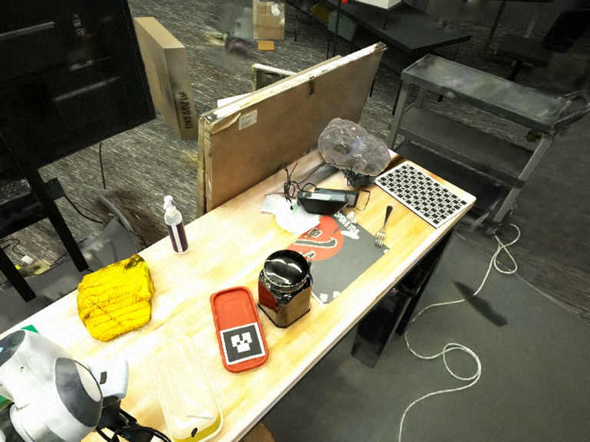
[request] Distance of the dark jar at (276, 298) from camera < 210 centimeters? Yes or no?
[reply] Yes.
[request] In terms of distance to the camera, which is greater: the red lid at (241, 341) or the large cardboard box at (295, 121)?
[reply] The large cardboard box.
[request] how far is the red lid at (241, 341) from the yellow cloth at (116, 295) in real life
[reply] Approx. 35.8 centimeters.
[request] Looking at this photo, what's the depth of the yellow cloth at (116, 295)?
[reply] Approx. 104.4 centimeters.
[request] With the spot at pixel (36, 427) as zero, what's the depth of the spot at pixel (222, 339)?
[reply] Approx. 52.6 centimeters.
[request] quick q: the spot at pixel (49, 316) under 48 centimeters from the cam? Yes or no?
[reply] No.
